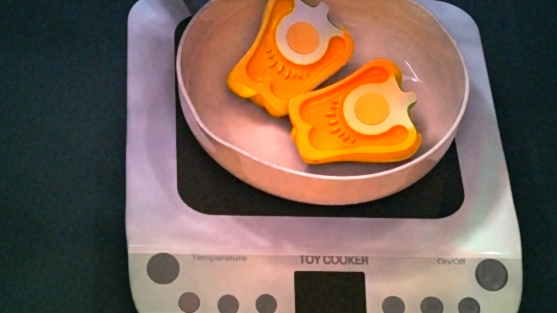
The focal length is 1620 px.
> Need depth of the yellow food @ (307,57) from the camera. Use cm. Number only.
66.1
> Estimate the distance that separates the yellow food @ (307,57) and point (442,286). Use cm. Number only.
11.1
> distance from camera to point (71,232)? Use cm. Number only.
65.6
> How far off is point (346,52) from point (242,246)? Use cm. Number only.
10.0
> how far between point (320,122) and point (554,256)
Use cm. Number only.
11.7
